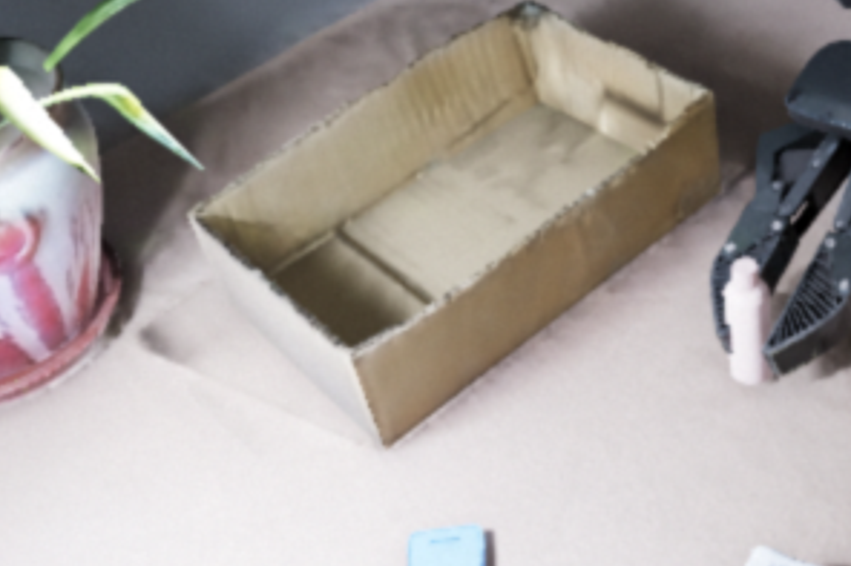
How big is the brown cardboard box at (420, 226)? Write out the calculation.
Real span: about 27.0 cm
Opposite edges: (270, 343), (641, 57)
Span in pixels = sqrt((641 - 270)^2 + (343 - 57)^2) = 468 px
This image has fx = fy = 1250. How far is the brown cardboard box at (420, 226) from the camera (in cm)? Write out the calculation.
Depth = focal length * real span / span in pixels = 1250 * 27.0 / 468 = 72.1 cm
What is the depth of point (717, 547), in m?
0.552
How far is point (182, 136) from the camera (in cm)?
89.9
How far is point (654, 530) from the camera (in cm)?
56.6
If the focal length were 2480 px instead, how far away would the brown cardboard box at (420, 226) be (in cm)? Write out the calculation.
Depth = focal length * real span / span in pixels = 2480 * 27.0 / 468 = 143.1 cm
